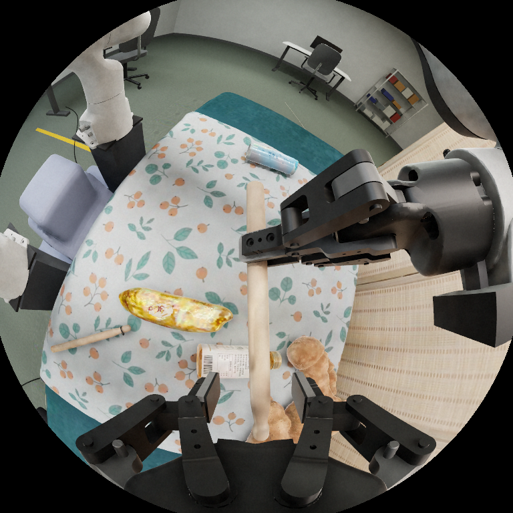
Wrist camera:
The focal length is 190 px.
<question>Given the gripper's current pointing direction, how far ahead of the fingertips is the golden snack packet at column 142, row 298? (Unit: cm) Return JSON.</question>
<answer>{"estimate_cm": 16.1}</answer>
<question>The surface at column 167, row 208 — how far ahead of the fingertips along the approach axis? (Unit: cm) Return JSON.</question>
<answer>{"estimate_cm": 23.0}</answer>
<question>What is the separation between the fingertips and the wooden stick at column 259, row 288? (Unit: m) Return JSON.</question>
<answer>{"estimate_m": 0.074}</answer>
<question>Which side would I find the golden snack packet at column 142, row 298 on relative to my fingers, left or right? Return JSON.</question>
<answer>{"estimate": "left"}</answer>
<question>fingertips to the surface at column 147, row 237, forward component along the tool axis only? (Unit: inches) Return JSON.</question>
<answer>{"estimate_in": 8.2}</answer>
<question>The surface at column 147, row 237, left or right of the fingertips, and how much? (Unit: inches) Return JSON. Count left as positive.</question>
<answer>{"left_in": 9.0}</answer>
